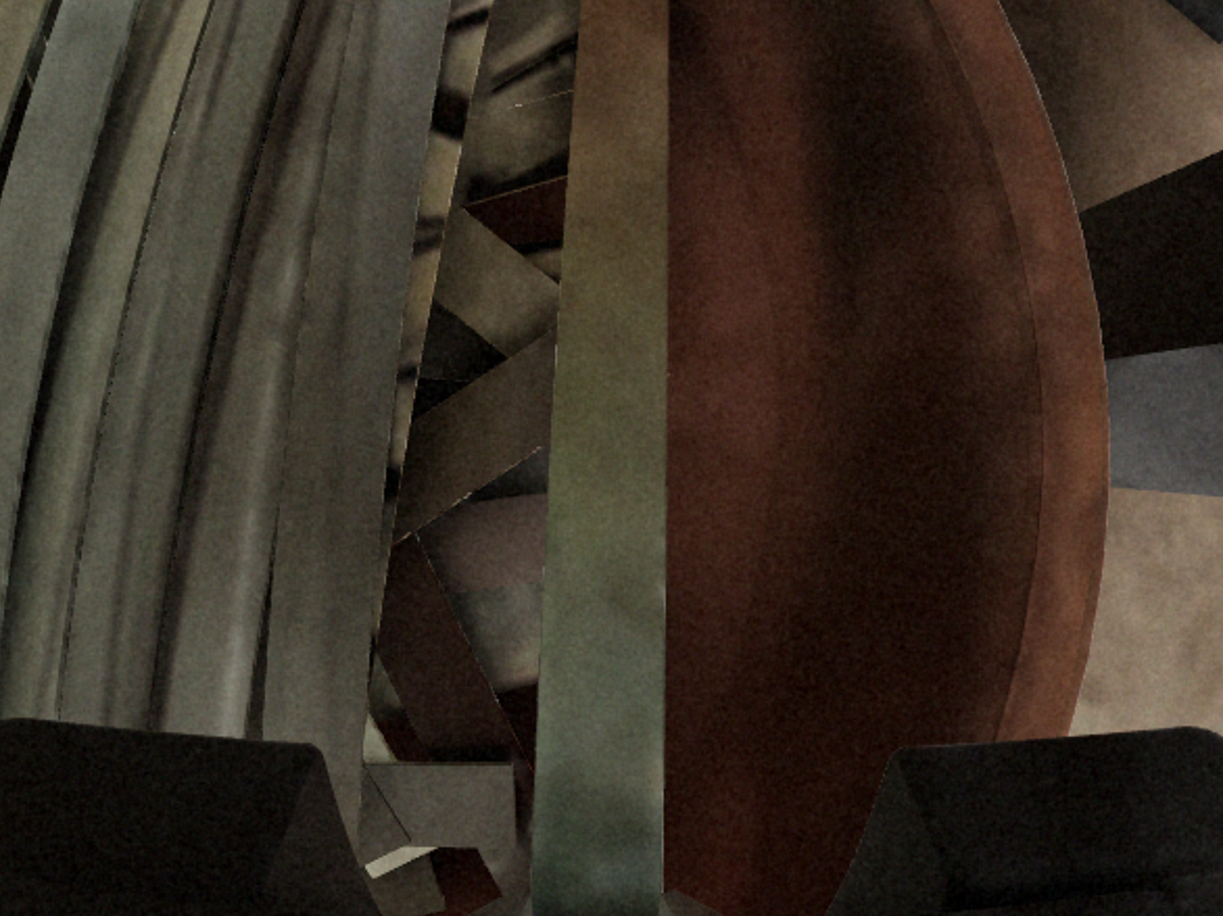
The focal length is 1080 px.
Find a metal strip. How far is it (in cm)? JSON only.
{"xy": [579, 670], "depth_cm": 16.7}
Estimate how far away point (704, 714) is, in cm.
22.9
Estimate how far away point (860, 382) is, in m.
0.21
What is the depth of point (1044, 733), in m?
0.16
